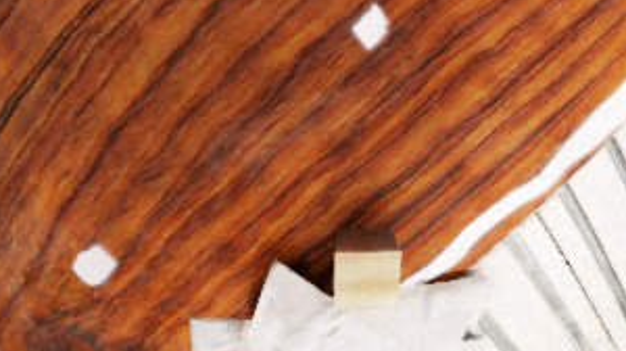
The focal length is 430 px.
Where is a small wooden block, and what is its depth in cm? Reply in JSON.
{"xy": [364, 253], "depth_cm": 18.5}
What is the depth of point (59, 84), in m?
0.192
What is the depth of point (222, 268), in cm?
21.9
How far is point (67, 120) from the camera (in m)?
0.198
